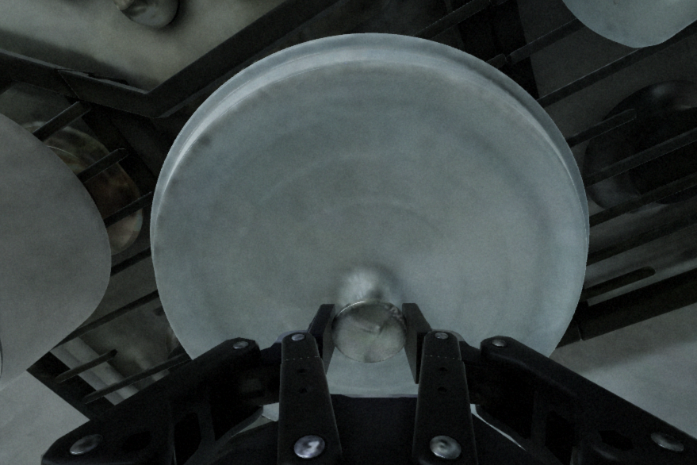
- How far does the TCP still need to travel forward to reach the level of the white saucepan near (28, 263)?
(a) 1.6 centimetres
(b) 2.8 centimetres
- b
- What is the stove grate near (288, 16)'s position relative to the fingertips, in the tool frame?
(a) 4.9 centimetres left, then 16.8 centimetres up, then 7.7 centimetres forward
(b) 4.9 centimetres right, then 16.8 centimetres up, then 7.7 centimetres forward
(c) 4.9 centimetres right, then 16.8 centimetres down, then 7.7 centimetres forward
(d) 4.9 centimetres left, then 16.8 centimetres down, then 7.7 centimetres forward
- a
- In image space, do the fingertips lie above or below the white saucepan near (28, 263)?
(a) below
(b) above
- a
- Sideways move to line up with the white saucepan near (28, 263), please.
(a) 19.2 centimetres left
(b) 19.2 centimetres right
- a
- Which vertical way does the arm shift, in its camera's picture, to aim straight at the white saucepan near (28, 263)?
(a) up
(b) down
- a
